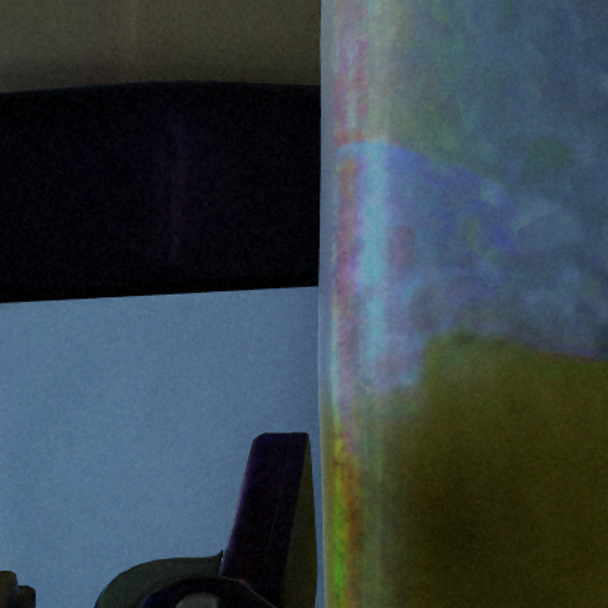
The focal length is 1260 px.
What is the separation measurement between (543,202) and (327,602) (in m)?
0.065

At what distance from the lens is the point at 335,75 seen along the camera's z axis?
7.17 inches

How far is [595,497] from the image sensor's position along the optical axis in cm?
16.9

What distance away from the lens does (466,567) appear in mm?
169

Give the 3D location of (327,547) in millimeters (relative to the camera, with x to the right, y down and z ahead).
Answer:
(3, 35, 181)

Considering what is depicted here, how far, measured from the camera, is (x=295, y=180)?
235 mm

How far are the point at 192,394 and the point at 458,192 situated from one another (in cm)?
7.9

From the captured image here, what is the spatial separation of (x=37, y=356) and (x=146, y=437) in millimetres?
25

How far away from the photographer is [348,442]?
0.177 m

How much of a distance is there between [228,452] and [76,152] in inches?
2.43

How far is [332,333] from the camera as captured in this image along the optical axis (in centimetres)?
18.0

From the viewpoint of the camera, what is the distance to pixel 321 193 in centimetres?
18.7

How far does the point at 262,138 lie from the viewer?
0.773 feet

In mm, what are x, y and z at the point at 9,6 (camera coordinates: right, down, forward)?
(-59, -60, 263)

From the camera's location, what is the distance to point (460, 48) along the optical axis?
0.571 feet

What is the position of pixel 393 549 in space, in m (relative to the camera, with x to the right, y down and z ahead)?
(0.012, 0.034, 0.172)

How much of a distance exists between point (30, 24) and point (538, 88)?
0.421 ft

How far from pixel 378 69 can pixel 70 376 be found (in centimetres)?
9.1
